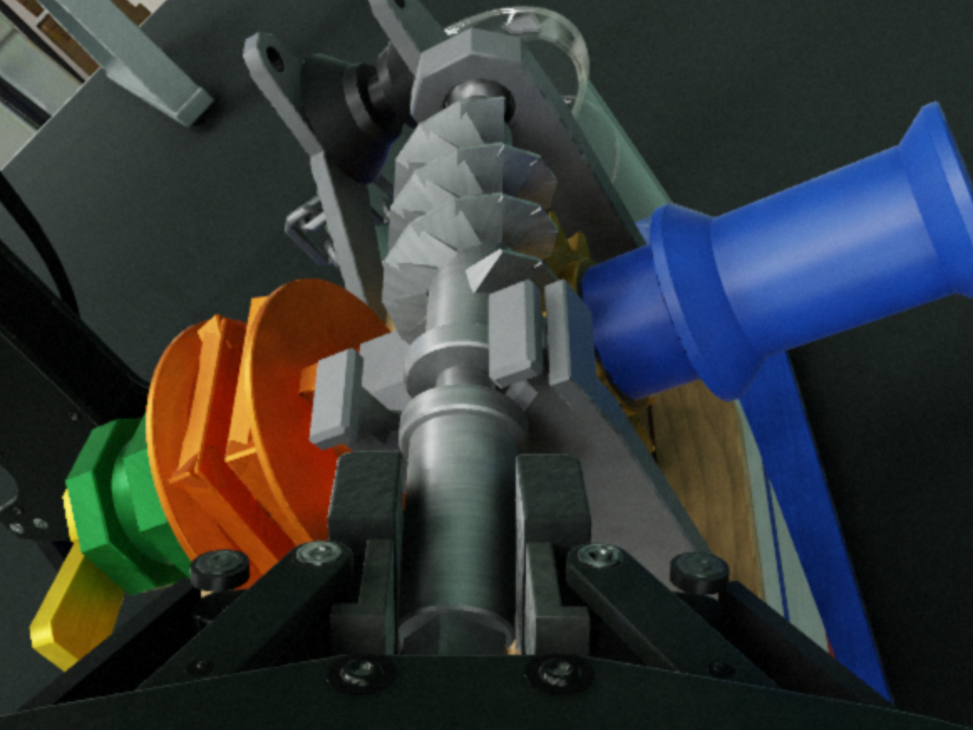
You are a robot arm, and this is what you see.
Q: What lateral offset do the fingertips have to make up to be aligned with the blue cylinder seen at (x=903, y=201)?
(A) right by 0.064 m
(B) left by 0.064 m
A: A
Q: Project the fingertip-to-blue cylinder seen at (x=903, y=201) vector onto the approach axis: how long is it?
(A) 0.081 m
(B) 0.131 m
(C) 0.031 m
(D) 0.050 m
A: C
